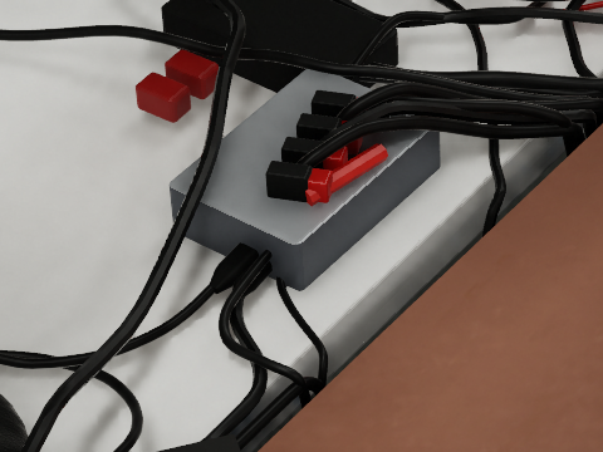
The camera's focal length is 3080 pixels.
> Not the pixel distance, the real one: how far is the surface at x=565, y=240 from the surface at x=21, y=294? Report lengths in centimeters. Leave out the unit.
20.2
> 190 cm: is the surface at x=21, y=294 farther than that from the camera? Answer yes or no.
No.
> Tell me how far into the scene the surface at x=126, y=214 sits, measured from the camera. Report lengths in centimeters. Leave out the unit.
116.8
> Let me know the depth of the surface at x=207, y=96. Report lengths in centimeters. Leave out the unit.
120.9
